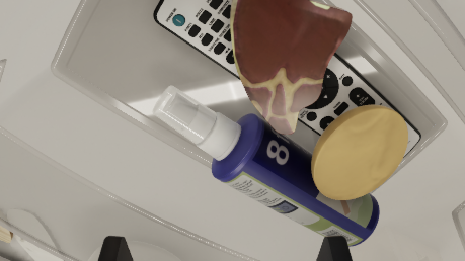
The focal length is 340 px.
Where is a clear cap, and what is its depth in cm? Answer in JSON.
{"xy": [170, 108], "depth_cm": 19.8}
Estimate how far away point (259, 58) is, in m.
0.18
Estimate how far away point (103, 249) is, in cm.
9.2
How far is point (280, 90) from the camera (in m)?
0.19
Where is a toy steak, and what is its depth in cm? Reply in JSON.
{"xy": [286, 32], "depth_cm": 17.2}
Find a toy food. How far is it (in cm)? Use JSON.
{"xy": [367, 150], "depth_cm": 20.1}
